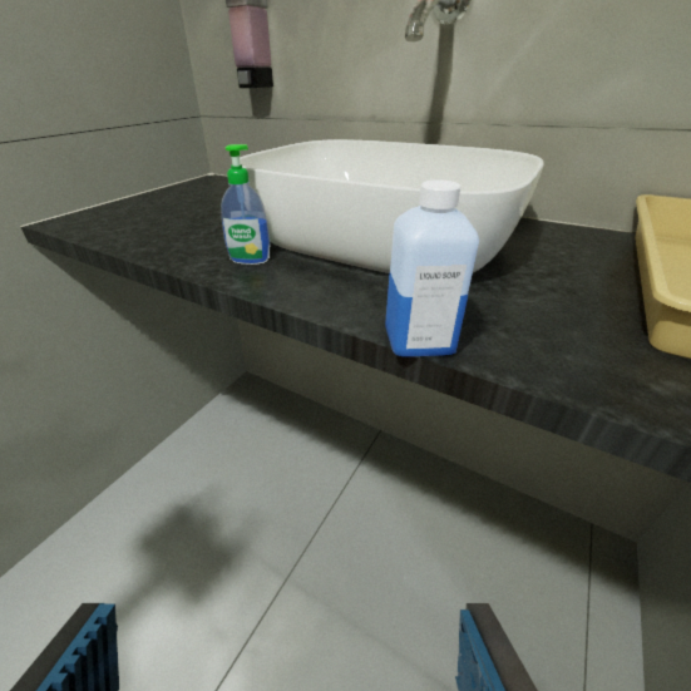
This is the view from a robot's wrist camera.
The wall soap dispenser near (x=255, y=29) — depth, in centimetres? about 75.2 cm
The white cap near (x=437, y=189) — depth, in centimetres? about 31.1 cm
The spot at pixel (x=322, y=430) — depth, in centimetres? about 130.6 cm
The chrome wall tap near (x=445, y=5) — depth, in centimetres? about 59.7 cm
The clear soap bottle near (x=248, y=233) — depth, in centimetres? about 54.1 cm
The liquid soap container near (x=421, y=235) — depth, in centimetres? about 31.8 cm
